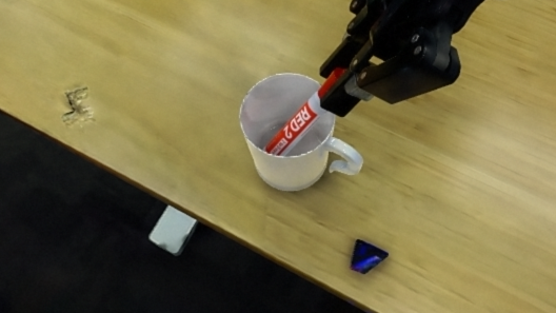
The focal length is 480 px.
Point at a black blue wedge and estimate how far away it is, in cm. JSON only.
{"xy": [365, 262], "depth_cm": 38.7}
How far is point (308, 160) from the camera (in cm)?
36.0
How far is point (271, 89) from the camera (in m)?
0.388
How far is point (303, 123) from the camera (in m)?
0.367
